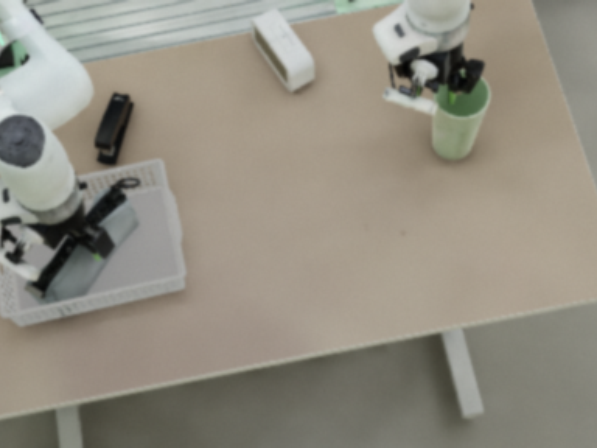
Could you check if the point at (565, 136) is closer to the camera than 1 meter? nope
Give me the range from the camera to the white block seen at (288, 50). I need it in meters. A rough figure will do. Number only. 1.8
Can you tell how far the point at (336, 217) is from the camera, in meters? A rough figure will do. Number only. 1.8
